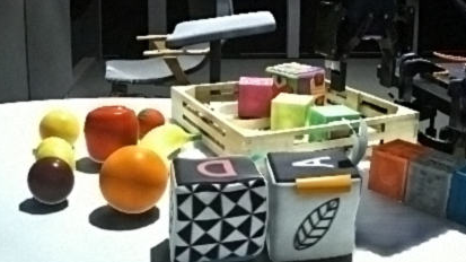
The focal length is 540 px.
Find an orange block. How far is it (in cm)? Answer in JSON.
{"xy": [383, 157], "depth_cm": 55.5}
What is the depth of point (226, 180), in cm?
41.5
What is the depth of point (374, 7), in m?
0.591
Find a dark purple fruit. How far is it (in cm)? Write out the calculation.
Position in the image: (53, 176)
Edge pixels: (50, 156), (50, 204)
Size in pixels = 204 - 156 = 48 px
True size ≈ 5.2 cm
Distance = focal length * true size / size in pixels = 540 * 5.2 / 48 = 58.5 cm
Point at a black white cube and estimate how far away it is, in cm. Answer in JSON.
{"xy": [212, 229], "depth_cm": 40.7}
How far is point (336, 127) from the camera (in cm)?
65.4
